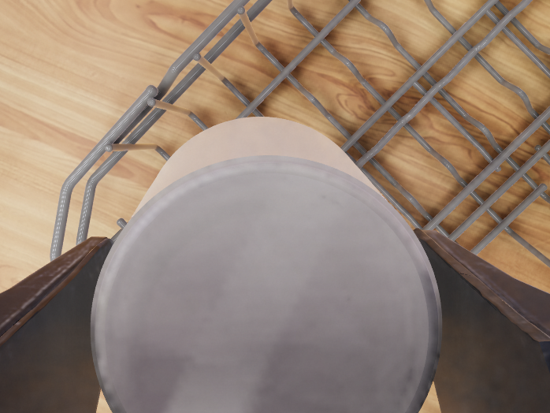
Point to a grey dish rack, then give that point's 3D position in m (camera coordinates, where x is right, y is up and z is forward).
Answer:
(113, 140), at (-0.076, 0.031, 0.287)

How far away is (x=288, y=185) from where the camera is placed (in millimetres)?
103

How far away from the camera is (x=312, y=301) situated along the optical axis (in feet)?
0.345

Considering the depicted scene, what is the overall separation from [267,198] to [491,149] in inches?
11.86

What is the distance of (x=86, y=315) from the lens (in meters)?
0.125

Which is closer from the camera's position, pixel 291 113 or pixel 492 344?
pixel 492 344

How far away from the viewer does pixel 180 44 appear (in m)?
0.377

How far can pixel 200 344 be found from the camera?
10.5 cm

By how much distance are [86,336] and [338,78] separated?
0.280 metres

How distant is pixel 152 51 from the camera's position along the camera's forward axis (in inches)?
14.88

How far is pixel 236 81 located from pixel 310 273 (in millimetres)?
288

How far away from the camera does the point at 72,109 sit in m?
0.384

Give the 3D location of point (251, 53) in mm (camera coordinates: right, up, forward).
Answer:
(-14, 93, 375)

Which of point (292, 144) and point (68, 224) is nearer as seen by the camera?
point (292, 144)

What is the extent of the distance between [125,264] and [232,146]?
0.117 feet

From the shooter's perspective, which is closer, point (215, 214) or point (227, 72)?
point (215, 214)

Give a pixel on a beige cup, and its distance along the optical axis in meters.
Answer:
[325, 285], 0.105 meters

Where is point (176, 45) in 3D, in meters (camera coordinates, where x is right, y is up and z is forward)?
(-0.061, 0.099, 0.377)

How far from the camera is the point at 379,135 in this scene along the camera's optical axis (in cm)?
37.5
